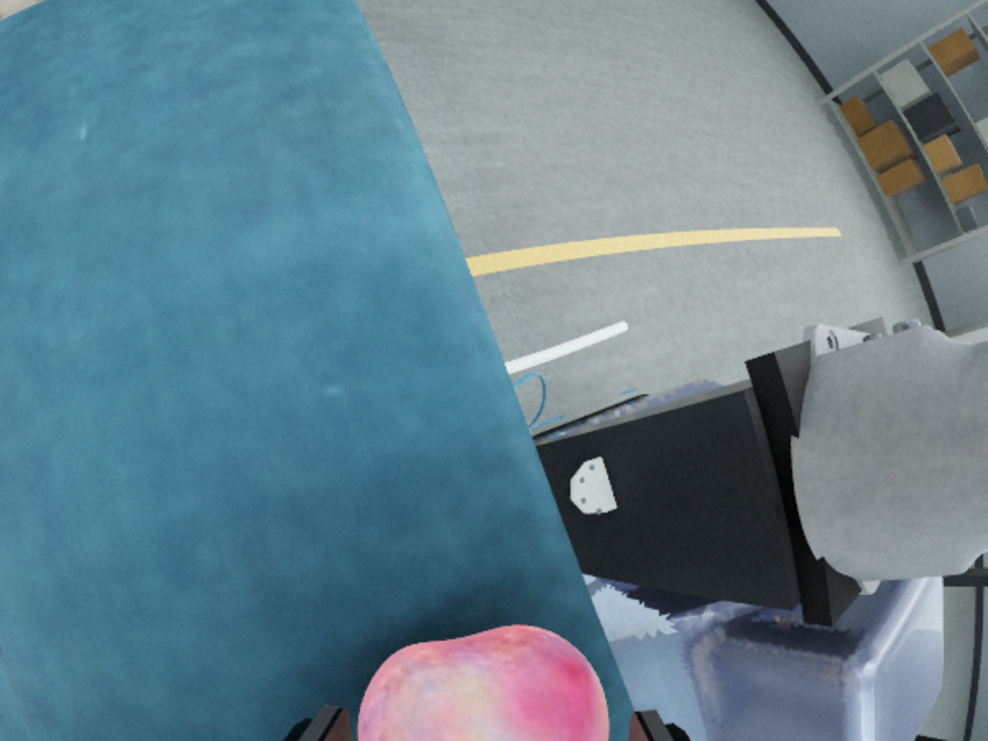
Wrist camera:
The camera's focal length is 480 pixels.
### What forward advance puts the fingertips level with point (881, 712), in cm?
~11.2 cm

### Along the gripper's pointing direction, would point (908, 418) lie beyond a 10 cm advance? Reply YES or NO.
NO

### Sideways and up-down adjustment to point the claw at point (908, 418), in cm?
right 20.3 cm, up 10.0 cm

### How far left/right must the TCP travel to sit in line with point (748, 620), in cm?
right 21.8 cm

